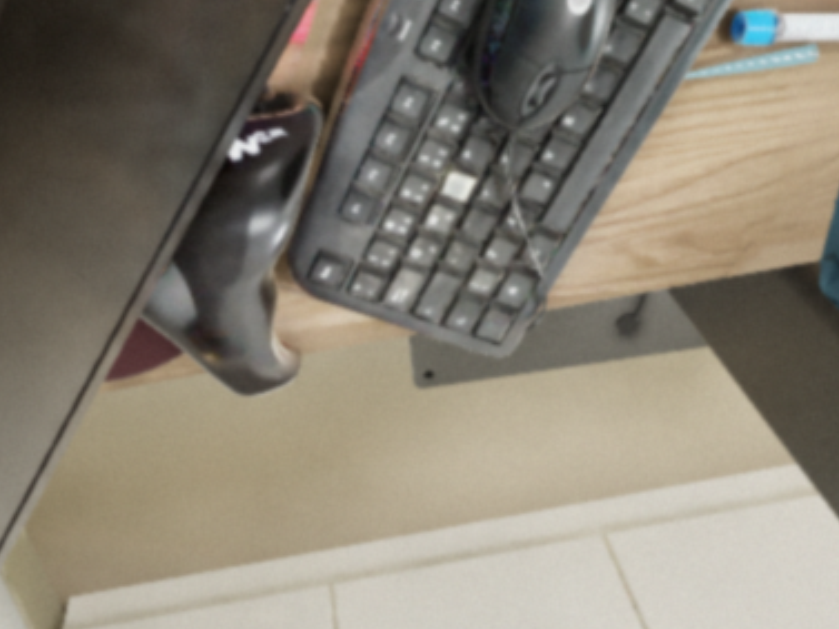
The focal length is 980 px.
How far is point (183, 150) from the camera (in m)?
0.342
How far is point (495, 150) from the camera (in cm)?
47.8
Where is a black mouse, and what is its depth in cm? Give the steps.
Pixel: (559, 32)
Endpoints: (480, 25), (600, 54)
Apparent size = √((600 − 480)² + (54 − 25)²) = 123 px
Physical size ≈ 5.4 cm
Distance = focal length × physical size ÷ apparent size = 980 × 5.4 ÷ 123 = 43.0 cm
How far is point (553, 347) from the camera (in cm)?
116.9
